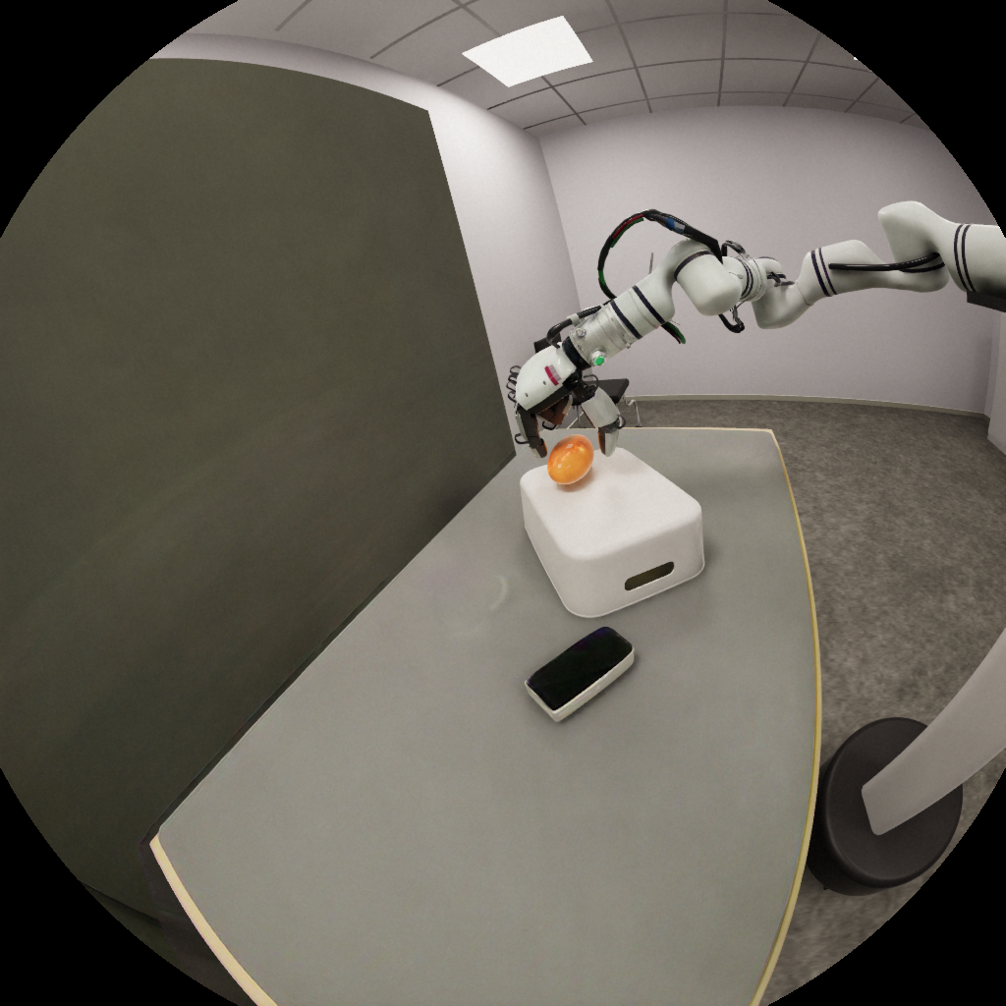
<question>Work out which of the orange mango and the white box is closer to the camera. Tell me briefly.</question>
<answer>The white box is the nearer one.</answer>
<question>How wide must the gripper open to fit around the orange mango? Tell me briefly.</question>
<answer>61 mm or so.</answer>
